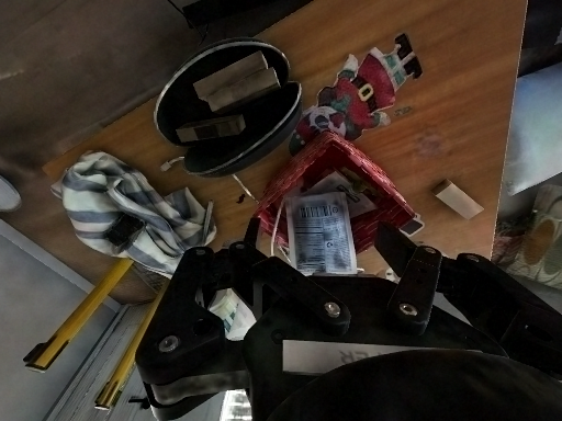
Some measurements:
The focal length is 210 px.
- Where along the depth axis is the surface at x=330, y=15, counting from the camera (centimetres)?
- 20.5 cm
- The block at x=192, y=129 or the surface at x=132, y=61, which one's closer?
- the block at x=192, y=129
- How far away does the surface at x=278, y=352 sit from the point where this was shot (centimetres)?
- 6.1 cm
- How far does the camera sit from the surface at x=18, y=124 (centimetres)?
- 123.5 cm
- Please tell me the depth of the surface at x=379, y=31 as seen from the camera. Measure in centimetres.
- 21.0 cm
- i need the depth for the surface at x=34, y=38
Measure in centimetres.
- 99.3 cm
